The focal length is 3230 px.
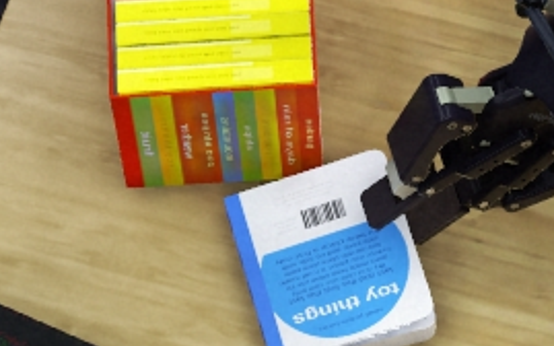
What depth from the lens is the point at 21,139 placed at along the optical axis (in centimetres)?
172.6

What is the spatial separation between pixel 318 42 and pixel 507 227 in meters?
0.152

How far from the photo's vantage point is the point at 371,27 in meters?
1.749

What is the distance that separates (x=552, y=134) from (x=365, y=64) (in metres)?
0.172

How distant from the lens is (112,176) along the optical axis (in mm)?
1713

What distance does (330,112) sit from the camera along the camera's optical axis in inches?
67.92

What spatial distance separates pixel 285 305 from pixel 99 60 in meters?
0.189

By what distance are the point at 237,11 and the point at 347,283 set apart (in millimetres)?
150

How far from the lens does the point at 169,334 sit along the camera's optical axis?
1.667 m

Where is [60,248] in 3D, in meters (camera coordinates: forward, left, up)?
(1.694, 0.114, -0.039)

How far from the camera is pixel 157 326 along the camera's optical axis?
1.670 metres

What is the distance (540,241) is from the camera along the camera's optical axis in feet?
5.520

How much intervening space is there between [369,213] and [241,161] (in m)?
0.090

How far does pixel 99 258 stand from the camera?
1690mm

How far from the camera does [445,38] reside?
1.744 metres

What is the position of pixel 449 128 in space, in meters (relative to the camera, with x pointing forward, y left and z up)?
(1.553, -0.083, 0.021)

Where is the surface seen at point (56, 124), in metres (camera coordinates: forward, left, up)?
(1.730, 0.118, 0.026)

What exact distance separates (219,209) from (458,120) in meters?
0.197
